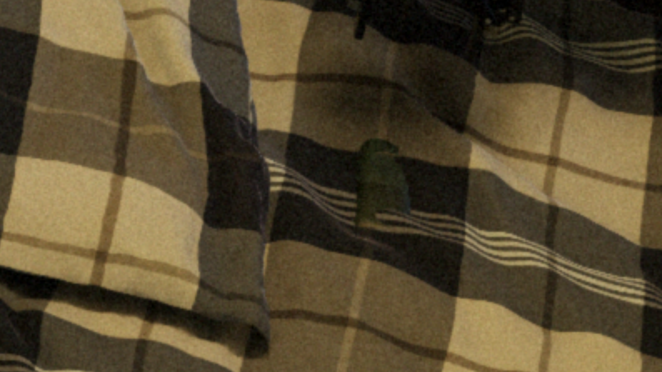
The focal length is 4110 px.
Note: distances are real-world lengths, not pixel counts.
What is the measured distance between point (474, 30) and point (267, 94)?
0.207 meters

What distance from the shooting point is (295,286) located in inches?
124.83

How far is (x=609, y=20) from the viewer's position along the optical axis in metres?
3.544

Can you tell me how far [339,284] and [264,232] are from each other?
0.243 feet

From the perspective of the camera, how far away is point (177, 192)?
3.155 metres

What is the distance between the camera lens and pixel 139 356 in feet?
10.072

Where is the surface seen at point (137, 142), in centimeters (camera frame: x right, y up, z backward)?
(-15.0, 3.4, -319.7)

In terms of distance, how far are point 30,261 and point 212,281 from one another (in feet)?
0.455

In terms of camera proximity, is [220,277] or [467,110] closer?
[220,277]

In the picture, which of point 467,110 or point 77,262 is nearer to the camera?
point 77,262

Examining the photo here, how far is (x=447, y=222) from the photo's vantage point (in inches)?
129.11

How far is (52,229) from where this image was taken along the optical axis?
3095 mm

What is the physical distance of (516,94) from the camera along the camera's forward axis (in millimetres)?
3431

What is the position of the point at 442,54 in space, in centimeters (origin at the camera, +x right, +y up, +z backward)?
(9.3, 11.0, -343.5)

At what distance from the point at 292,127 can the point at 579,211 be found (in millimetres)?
245

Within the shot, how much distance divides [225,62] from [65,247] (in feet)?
0.964

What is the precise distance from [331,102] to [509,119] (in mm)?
153

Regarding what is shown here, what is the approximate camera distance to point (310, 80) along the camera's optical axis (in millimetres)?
3397

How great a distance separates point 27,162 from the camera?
3.126 m

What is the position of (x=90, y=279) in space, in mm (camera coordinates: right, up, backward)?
(-180, -70, -3090)
